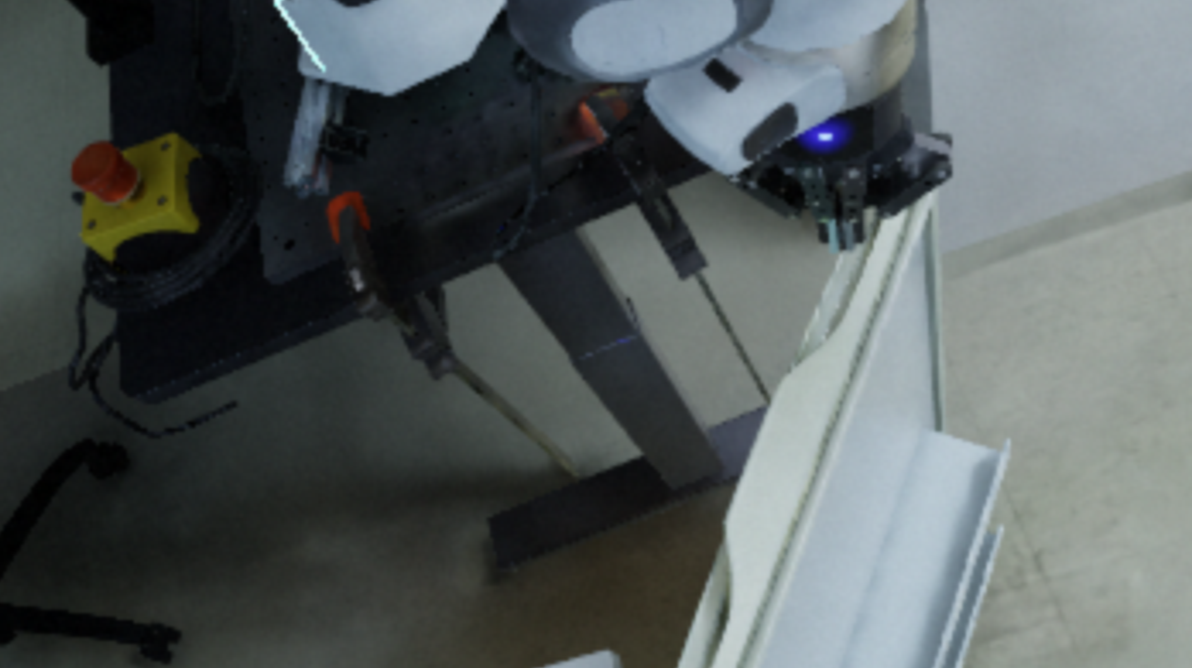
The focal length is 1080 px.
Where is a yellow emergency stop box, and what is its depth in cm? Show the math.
Position in the image: (162, 190)
Edge pixels: (82, 211), (225, 196)
Size in pixels = sqrt((225 - 82)^2 + (211 - 196)^2) = 144 px
True size ≈ 10.6 cm
Distance from the camera = focal length * true size / size in pixels = 1080 * 10.6 / 144 = 79.5 cm
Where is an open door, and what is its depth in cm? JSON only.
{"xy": [895, 553], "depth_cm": 103.1}
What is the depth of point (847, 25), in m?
0.470
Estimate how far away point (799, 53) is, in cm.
48.3
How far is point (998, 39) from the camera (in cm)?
119.5
